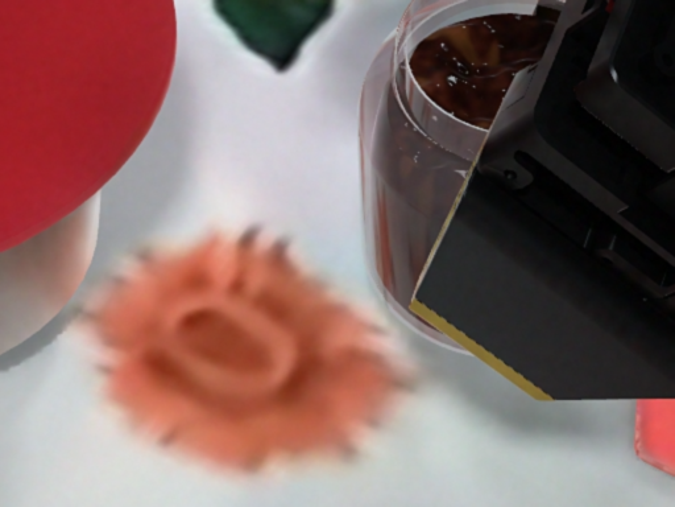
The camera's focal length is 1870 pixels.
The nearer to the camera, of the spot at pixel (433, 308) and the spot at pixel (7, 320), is the spot at pixel (433, 308).
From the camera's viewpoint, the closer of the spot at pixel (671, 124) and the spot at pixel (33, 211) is the spot at pixel (671, 124).
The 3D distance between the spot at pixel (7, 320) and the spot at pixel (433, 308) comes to 0.115 m.
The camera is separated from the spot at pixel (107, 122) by 0.395 m.
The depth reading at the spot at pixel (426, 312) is 0.357 m.
